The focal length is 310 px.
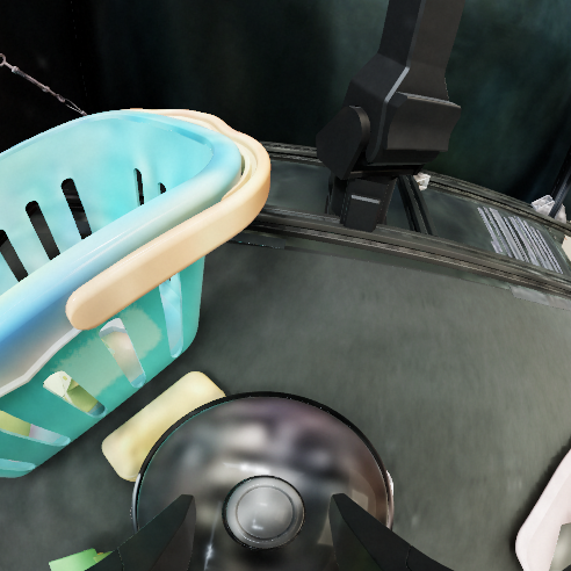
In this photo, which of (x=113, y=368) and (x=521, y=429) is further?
(x=521, y=429)

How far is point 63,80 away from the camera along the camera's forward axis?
0.30 metres

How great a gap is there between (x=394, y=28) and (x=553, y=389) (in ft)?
0.99

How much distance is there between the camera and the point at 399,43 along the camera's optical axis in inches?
5.96

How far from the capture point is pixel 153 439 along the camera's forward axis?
0.14 meters

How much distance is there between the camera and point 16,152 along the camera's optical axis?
0.461 feet

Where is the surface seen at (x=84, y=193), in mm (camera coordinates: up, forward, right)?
(72, 194, -151)

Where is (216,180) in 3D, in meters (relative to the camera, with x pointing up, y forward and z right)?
(0.035, 0.098, -0.023)

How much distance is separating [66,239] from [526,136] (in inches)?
23.10

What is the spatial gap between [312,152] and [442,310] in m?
0.27

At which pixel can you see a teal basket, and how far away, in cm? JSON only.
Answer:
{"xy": [85, 273], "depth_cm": 6.9}

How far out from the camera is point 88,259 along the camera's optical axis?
0.07m

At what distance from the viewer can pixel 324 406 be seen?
143mm

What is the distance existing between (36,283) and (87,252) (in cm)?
1.6

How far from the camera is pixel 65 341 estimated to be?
0.07 meters

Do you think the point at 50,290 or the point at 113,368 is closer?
the point at 50,290

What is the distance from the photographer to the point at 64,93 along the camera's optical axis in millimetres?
312

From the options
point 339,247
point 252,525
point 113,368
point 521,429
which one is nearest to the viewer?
point 252,525
